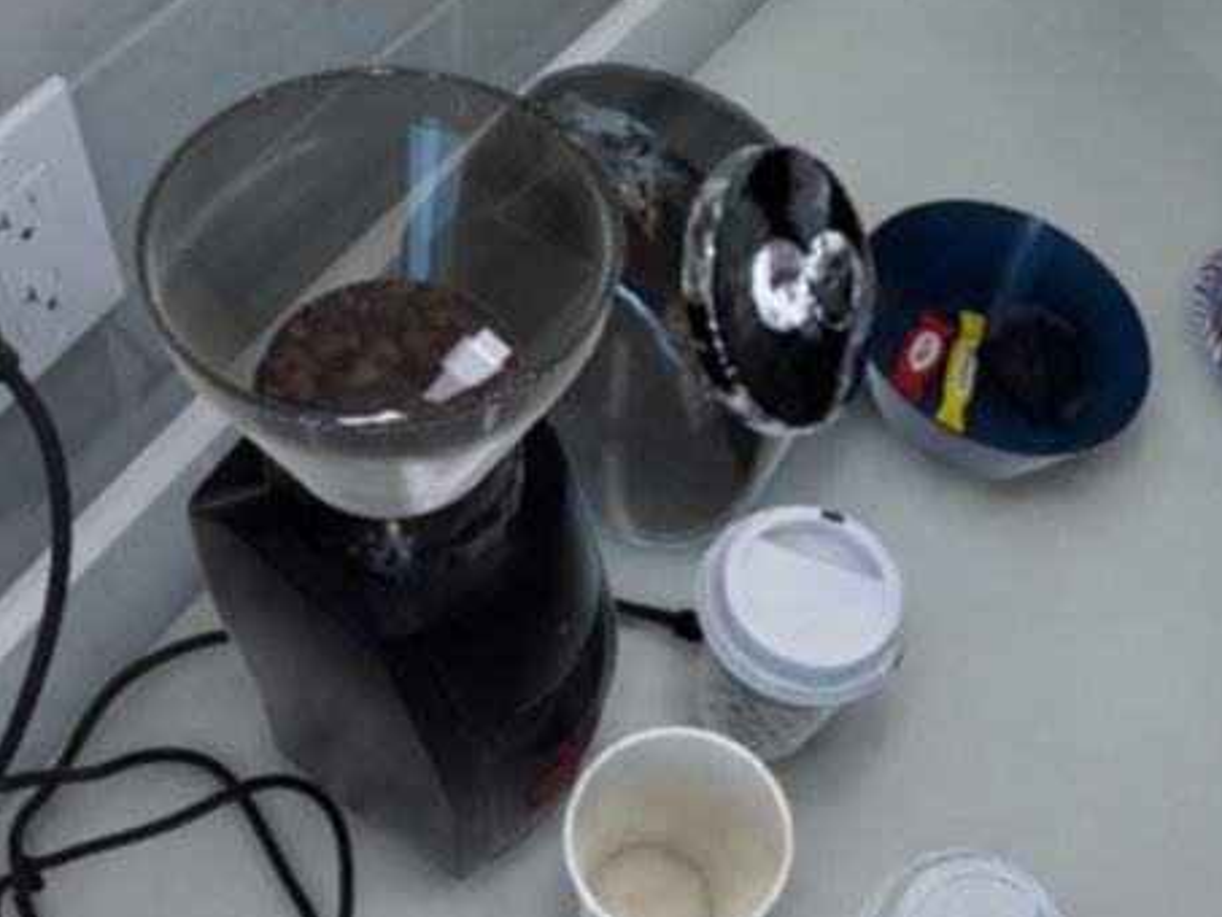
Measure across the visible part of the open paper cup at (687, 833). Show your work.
Real size ≈ 8.8 cm
Edge pixels: (577, 889), (779, 788)
Size in the image = √((779 - 577)² + (889 - 788)²) = 226 px
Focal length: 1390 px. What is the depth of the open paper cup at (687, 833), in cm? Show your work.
Distance from the camera = focal length · real size / size in the image = 1390 · 8.8 / 226 = 54.1 cm
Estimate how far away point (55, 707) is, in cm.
62.5
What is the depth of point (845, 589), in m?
0.554
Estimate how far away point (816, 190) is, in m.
0.589
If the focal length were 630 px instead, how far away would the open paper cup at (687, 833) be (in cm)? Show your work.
Distance from the camera = focal length · real size / size in the image = 630 · 8.8 / 226 = 24.5 cm
